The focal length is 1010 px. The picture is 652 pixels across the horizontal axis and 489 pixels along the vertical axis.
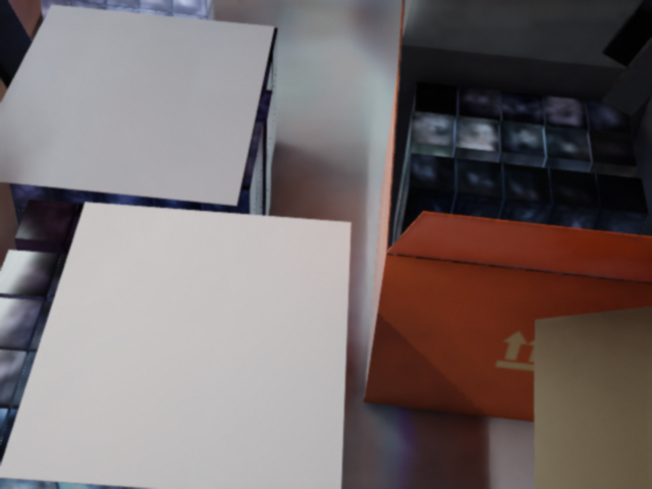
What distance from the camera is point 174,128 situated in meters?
0.824

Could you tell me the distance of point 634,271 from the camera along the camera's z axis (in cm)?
65.6

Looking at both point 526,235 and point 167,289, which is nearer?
point 526,235

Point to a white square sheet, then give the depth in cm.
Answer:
(254,395), 64.0 cm

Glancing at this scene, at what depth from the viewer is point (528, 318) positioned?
0.721m

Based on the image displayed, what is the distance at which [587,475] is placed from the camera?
574 millimetres

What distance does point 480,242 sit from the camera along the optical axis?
623mm

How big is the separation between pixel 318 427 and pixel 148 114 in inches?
13.22

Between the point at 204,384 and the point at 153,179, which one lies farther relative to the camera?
the point at 153,179

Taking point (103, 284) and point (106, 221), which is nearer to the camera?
point (103, 284)

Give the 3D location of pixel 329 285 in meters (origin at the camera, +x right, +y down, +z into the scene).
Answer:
(0.003, 0.029, 0.712)

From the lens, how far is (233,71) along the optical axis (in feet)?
2.907

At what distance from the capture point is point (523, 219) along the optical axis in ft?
2.634

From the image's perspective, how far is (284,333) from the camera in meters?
0.678

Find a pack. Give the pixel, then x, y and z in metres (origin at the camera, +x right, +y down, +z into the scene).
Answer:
(21,273), at (-0.213, 0.020, 0.706)

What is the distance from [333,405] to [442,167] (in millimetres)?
254

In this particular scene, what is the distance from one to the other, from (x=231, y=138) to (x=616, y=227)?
1.038 feet

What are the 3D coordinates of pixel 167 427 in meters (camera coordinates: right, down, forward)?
(-0.097, 0.112, 0.619)

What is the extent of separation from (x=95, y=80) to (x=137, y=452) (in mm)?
380
